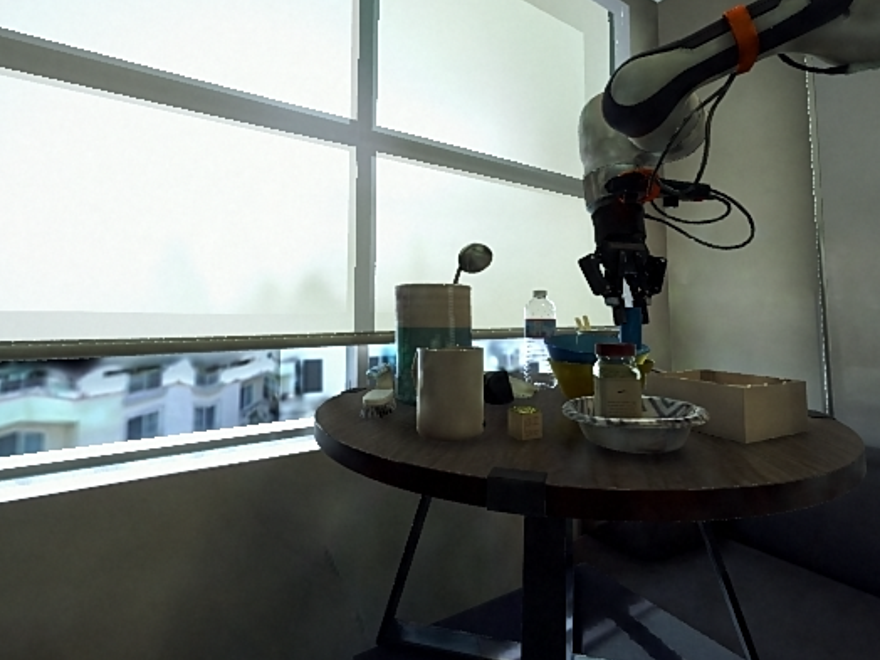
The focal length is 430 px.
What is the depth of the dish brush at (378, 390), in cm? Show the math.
Real size ≈ 7.3 cm
Edge pixels: (378, 364), (378, 416)
Apparent size = 416 - 364 = 52 px
Depth = focal length * real size / apparent size = 430 * 7.3 / 52 = 60.4 cm
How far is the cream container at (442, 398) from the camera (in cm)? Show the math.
Real size ≈ 10.2 cm
Edge pixels: (446, 347), (446, 441)
Apparent size = 441 - 347 = 94 px
Depth = focal length * real size / apparent size = 430 * 10.2 / 94 = 46.7 cm
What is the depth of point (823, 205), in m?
1.593
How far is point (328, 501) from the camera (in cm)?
112.8
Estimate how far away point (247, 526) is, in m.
1.021
